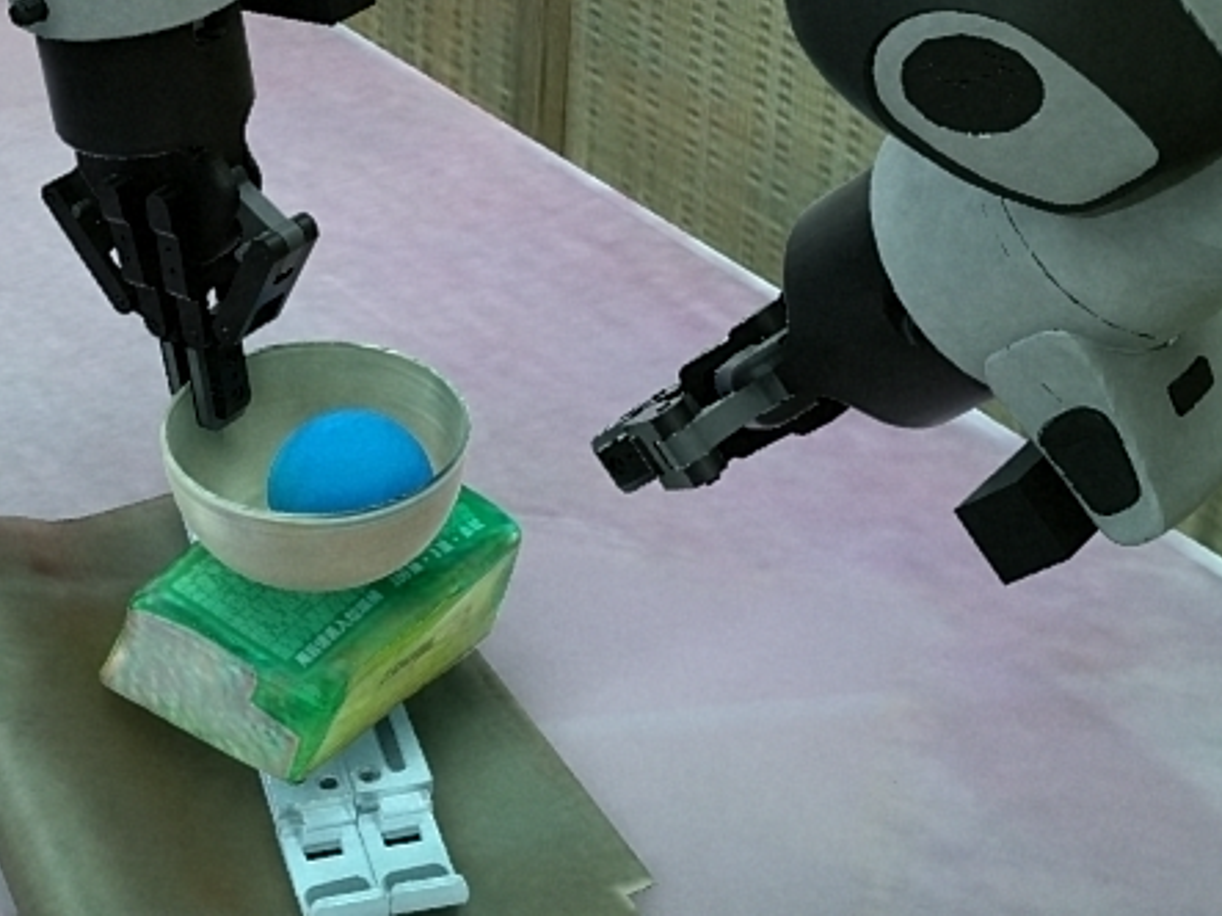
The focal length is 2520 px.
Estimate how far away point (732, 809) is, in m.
0.973
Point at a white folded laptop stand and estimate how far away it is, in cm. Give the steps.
Position in the image: (321, 818)
Edges: (283, 852), (431, 802)
Apparent size = √((431 - 283)² + (852 - 802)²) = 156 px
Real size ≈ 5.9 cm
Distance from the camera = focal length · real size / apparent size = 2520 · 5.9 / 156 = 95.3 cm
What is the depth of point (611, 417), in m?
1.192
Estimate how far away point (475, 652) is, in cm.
104.7
